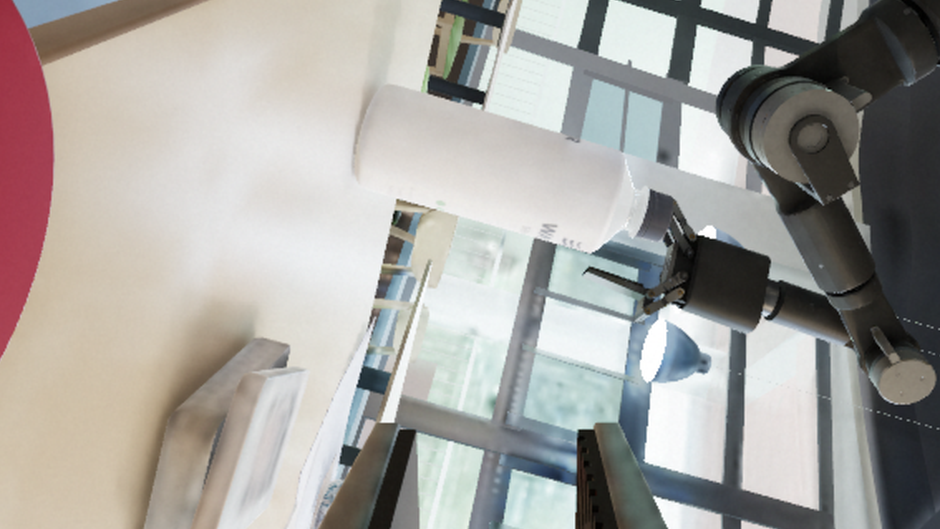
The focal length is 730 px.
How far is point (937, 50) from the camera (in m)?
0.59
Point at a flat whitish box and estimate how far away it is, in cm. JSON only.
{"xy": [264, 395], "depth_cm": 24.7}
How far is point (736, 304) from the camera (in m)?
0.78
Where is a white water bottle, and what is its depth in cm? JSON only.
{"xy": [488, 166], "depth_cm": 42.1}
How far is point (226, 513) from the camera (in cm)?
24.0
